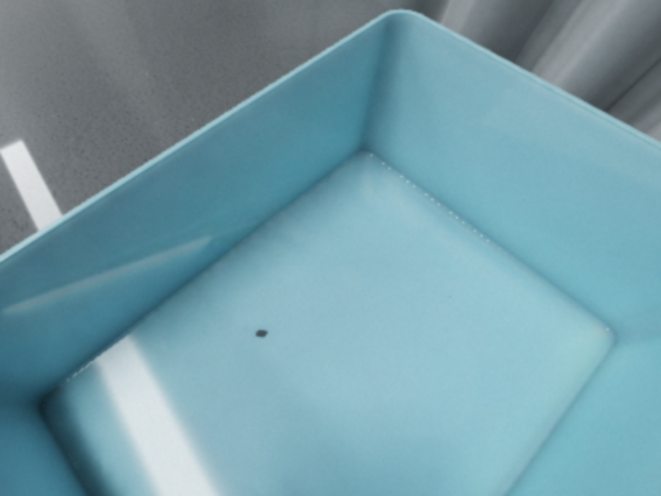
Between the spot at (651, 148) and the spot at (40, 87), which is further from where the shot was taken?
the spot at (40, 87)
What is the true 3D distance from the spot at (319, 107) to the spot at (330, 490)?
~22.0 cm
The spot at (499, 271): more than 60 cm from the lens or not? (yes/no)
no
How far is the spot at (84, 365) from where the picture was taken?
~17.9 cm
